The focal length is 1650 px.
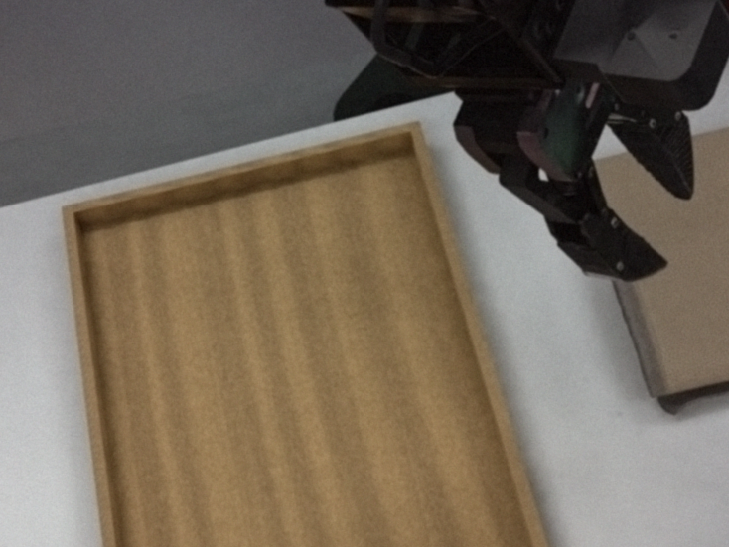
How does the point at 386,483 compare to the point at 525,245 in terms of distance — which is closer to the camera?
the point at 386,483

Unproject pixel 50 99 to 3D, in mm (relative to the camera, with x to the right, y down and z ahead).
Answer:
(-442, -244, 2325)

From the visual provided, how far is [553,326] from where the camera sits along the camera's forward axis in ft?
3.561

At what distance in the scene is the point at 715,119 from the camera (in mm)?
1168

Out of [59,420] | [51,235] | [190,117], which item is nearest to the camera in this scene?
[59,420]

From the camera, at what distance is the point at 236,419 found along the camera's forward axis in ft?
3.495

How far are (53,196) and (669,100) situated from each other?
23.36 inches

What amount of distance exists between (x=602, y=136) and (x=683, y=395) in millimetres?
224

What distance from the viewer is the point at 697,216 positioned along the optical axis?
1.094 metres

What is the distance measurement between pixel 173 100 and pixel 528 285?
1.274 metres

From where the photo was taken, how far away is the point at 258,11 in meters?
2.377

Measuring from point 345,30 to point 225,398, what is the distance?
4.373 feet

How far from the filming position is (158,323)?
3.665 ft

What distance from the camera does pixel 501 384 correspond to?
3.493 ft

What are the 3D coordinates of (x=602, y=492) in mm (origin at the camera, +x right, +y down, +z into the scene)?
(146, 134, 1011)

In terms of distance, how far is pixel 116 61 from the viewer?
7.721 feet

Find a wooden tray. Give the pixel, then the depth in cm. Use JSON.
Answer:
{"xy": [105, 477], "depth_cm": 103.3}

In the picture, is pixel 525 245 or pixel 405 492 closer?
pixel 405 492
